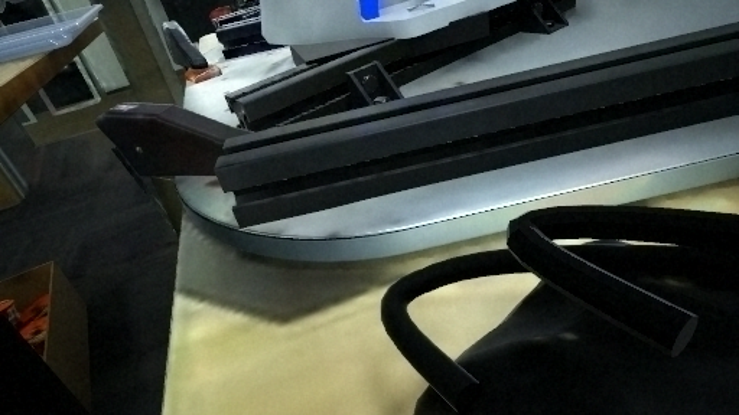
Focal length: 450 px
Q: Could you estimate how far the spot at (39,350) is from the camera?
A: 130.0cm.
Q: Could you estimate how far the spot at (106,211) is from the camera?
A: 214.7cm.
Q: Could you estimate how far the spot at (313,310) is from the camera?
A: 13.9cm.
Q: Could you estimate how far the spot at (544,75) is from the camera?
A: 15.8cm.
